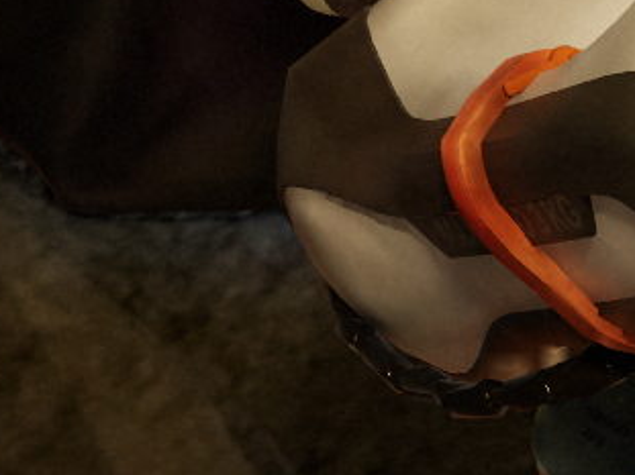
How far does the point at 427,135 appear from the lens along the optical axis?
0.986 metres

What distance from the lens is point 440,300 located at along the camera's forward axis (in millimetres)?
1025

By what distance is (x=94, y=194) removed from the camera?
1560 millimetres

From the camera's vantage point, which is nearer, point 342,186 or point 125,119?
point 342,186

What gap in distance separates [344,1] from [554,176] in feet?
1.009

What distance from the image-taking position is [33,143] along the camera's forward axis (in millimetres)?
1574

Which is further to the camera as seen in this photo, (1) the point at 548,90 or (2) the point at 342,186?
(2) the point at 342,186

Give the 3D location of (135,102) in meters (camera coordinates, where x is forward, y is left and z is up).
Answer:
(1.555, 0.063, 0.047)

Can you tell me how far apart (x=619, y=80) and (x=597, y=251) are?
0.172ft

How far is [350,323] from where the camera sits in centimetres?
106.0

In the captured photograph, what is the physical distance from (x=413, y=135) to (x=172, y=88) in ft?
1.826

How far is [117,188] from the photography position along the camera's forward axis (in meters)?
1.557

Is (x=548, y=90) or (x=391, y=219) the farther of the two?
(x=391, y=219)

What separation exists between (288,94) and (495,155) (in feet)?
0.414

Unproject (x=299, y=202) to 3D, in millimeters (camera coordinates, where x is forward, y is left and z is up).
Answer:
(1055, 4, 8)

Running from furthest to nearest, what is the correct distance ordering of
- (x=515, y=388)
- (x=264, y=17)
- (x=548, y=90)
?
(x=264, y=17), (x=515, y=388), (x=548, y=90)

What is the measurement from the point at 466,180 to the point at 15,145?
2.148 feet

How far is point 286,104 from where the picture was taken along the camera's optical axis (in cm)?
105.6

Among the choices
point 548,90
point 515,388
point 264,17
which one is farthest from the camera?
point 264,17

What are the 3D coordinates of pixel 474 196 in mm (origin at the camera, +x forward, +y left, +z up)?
(945, -33, 9)

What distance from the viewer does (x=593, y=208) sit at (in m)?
0.911

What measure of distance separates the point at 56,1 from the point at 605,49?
2.231 feet

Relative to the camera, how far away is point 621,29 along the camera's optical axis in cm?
89.9
